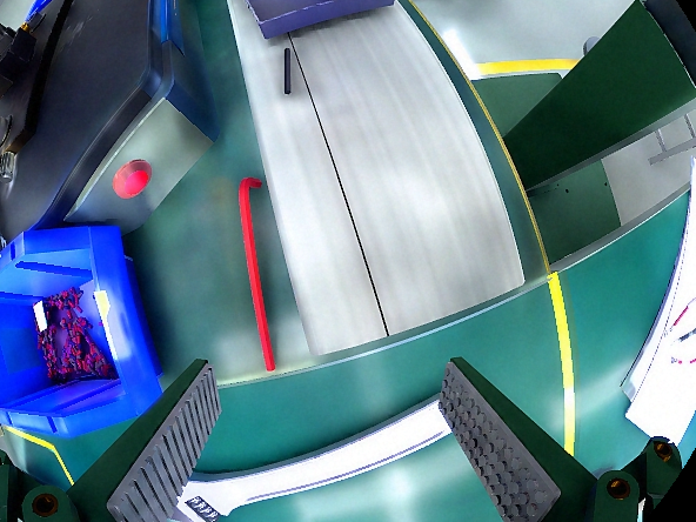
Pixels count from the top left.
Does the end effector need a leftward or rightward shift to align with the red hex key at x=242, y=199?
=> Left
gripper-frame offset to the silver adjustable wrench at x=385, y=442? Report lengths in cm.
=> 3.8 cm to the right, 7.9 cm down, 3.9 cm forward
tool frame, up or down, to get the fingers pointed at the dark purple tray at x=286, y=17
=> Up
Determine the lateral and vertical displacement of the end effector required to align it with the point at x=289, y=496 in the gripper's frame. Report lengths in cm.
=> 2.7 cm to the left, 14.8 cm down
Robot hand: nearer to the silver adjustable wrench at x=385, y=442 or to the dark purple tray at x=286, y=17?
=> The silver adjustable wrench
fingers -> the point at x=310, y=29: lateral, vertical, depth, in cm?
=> 1.0 cm to the left, 20.0 cm up, 8.7 cm forward
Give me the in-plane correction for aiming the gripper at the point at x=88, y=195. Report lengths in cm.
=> 13.9 cm to the left, 7.7 cm up
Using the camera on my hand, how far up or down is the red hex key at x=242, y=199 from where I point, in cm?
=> 7.2 cm up
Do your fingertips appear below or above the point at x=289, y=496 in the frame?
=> Above
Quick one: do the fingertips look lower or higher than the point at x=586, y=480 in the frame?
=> Higher
